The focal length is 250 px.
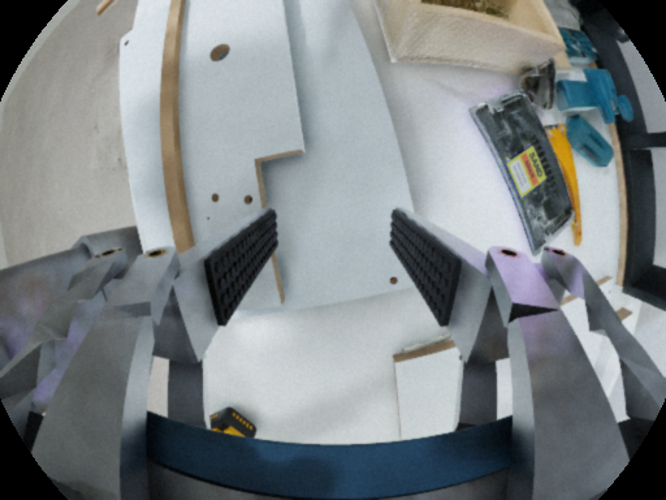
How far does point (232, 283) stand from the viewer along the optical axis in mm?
70

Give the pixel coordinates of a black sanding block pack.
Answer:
(539, 205)

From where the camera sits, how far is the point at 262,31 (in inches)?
5.60

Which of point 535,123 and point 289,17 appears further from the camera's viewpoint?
point 535,123

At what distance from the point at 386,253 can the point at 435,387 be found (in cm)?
17.4

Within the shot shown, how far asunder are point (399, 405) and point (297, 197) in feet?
0.816

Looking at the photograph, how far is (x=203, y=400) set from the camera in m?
0.041

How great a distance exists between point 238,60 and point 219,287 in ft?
0.608

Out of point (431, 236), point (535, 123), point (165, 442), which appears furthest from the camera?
point (535, 123)

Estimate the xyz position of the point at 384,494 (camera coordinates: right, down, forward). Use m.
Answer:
(0.004, 0.017, 0.012)

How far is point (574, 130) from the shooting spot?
169 millimetres

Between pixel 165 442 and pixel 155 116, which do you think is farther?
pixel 155 116

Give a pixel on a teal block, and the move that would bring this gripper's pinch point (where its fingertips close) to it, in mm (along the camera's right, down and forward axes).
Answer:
(579,134), offset (287, -122, 36)

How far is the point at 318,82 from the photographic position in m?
0.170

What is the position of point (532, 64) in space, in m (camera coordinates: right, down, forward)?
(0.211, -0.196, 0.152)

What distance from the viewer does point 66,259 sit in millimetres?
147

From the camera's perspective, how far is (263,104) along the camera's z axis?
15.6 centimetres

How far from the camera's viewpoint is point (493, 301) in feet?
0.143

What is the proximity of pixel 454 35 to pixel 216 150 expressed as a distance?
0.215 m
